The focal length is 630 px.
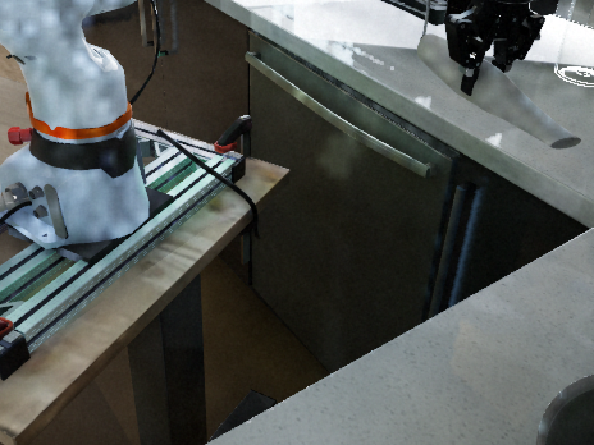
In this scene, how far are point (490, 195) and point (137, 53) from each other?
133.6cm

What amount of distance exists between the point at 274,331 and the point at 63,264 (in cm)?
100.8

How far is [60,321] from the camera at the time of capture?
79.7 centimetres

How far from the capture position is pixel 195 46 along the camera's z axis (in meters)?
1.586

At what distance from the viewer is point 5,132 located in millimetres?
1172

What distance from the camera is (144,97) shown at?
1.989 meters

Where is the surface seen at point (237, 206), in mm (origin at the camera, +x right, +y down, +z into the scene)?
(-93, -26, 1022)

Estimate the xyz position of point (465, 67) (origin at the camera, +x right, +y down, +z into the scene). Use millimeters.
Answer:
(207, -191, 755)

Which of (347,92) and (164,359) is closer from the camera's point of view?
(164,359)

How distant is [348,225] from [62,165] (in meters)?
0.605

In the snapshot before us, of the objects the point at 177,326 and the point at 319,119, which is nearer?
the point at 177,326

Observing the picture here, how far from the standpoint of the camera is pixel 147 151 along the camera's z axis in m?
1.123

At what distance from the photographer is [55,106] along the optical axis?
767 mm

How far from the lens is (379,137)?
1087mm

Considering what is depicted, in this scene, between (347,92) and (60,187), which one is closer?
(60,187)

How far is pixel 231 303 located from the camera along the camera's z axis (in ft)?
6.288

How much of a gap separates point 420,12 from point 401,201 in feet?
1.226
